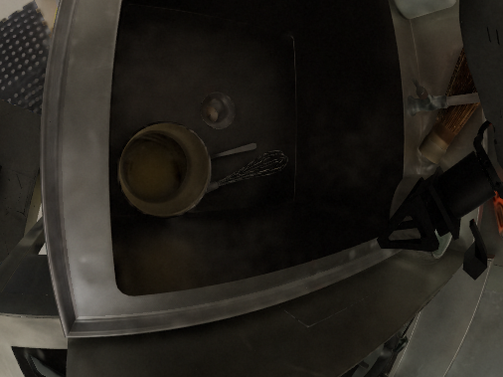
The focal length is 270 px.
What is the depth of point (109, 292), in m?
0.233
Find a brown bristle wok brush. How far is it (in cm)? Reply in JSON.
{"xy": [457, 114], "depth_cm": 35.4}
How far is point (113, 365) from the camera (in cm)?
18.3
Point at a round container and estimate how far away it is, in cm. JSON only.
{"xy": [150, 164], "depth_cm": 56.9}
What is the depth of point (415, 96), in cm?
45.5
